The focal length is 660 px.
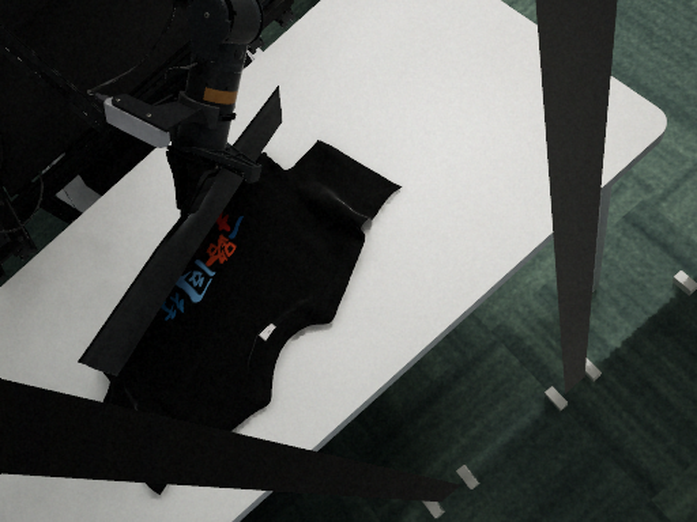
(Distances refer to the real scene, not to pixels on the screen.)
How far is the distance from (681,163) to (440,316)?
1.06 meters

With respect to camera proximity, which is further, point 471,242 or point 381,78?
point 381,78

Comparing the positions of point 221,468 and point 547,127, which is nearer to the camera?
point 547,127

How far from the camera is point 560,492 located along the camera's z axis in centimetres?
146.0

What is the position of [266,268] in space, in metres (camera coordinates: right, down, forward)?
(-0.126, 0.011, 1.006)

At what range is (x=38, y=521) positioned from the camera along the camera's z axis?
0.98m

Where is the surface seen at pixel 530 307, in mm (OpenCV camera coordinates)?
(448, 116, 1621)

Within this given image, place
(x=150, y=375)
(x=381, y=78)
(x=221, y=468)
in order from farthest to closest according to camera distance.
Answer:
(x=381, y=78) > (x=150, y=375) > (x=221, y=468)

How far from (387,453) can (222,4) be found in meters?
1.21

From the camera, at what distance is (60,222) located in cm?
218.8

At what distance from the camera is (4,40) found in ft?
3.20

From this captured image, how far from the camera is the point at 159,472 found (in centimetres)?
46.2

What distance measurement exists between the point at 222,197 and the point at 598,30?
0.61 meters

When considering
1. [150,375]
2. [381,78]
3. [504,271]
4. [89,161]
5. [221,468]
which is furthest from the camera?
[89,161]

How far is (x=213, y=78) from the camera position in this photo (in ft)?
2.33

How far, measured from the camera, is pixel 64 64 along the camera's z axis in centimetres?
129.4

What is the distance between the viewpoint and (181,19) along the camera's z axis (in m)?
1.24

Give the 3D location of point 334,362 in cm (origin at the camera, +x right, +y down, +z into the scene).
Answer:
(-2.0, 14.3, 92.6)

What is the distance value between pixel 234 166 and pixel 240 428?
0.40 meters

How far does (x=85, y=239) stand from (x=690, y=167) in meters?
1.40

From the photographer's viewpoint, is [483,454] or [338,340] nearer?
[338,340]

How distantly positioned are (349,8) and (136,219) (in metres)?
0.52

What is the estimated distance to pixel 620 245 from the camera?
1.61 metres
